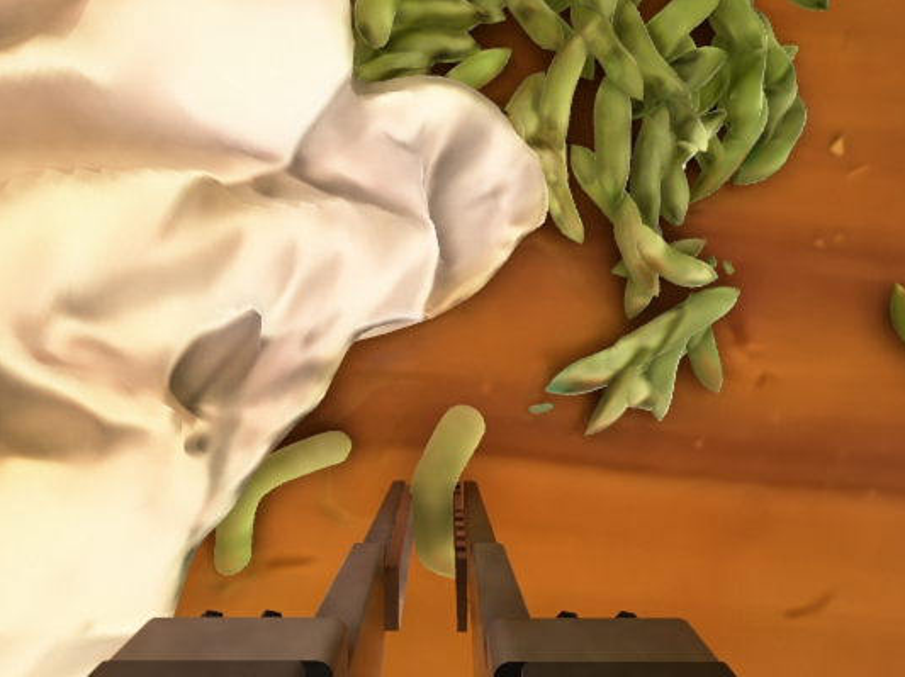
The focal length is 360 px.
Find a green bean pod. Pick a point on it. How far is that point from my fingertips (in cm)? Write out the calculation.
Where the fingertips would meet: at (434, 506), depth ≈ 11.2 cm
Green bean pod: at (428, 492), depth ≈ 10.3 cm
Ahead = object depth − fingertip depth = 10.3 − 11.2 = -0.9 cm
Right of the fingertips ≈ -0.1 cm
Down from the fingertips ≈ -0.8 cm
Distance = √(ahead² + right² + down²) = √((-0.9)² + (-0.1)² + (-0.8)²) = 1.2 cm
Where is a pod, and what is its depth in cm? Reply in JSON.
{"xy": [780, 150], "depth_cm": 12.9}
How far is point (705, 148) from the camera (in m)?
0.126
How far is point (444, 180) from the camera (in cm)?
12.8
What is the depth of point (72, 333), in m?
0.076
